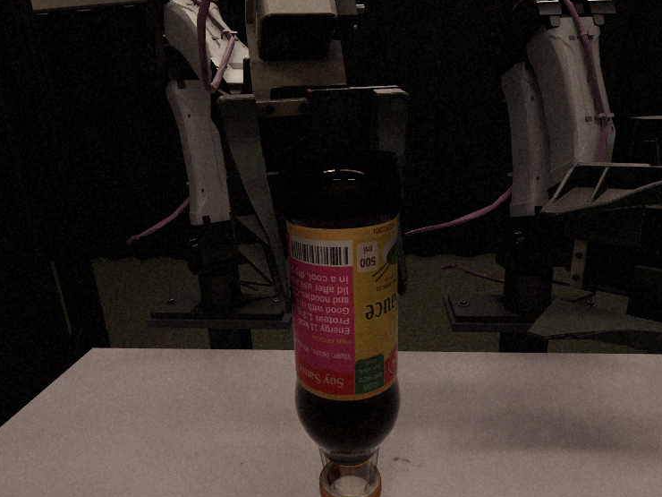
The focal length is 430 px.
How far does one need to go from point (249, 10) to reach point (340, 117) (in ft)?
0.259

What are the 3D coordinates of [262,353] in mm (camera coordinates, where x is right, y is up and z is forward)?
(-93, -142, 577)

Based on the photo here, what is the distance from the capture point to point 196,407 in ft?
1.554

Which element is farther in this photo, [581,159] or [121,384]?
[121,384]

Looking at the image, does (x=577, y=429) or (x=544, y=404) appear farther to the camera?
(x=544, y=404)

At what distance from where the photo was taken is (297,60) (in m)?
0.256

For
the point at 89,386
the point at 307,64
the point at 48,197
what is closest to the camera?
the point at 307,64

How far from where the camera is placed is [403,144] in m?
0.262

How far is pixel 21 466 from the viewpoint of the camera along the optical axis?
403 millimetres

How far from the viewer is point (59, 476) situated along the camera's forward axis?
1.275 feet

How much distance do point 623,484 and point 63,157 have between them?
5.301 feet

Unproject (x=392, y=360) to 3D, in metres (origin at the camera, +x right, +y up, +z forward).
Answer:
(0.034, -0.063, 0.239)

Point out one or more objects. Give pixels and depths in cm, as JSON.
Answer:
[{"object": "soy sauce bottle", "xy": [329, 304], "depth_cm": 21.6}]

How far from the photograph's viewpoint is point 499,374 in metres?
0.507

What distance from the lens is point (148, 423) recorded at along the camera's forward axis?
1.486ft

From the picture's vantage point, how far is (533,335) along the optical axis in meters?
0.315

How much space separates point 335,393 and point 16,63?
152.7 centimetres

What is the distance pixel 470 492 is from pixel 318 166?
12.25 inches
